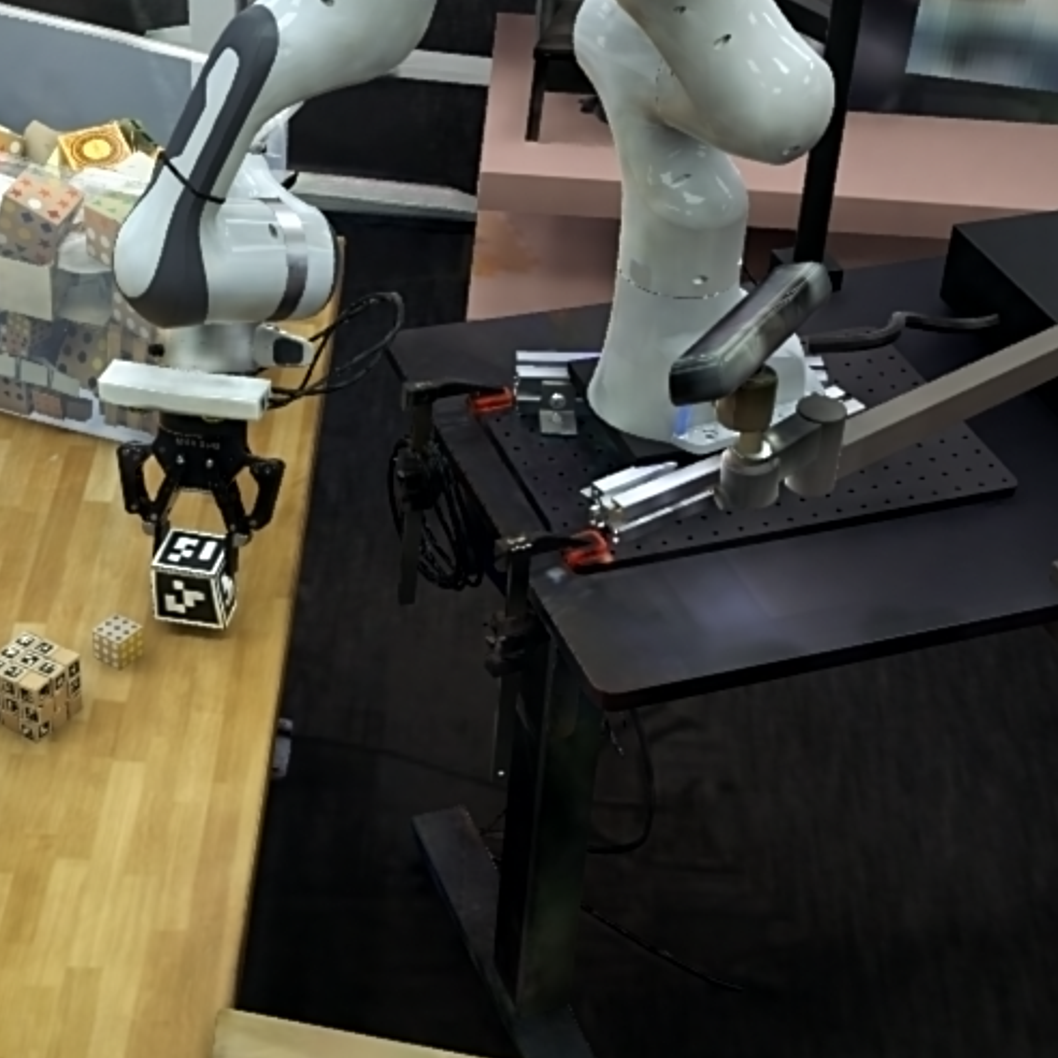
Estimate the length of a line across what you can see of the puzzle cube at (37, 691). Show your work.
Real size ≈ 7.7 cm
Edge pixels: (3, 649), (64, 724)
Size in pixels = √((64 − 3)² + (724 − 649)²) = 97 px
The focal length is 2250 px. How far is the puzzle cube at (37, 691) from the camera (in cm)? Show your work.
Depth = focal length × real size / size in pixels = 2250 × 7.7 / 97 = 178.6 cm
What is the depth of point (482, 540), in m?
2.273
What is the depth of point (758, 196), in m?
3.562
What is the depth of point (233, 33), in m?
1.640
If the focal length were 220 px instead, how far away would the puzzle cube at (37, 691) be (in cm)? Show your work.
Depth = focal length × real size / size in pixels = 220 × 7.7 / 97 = 17.5 cm
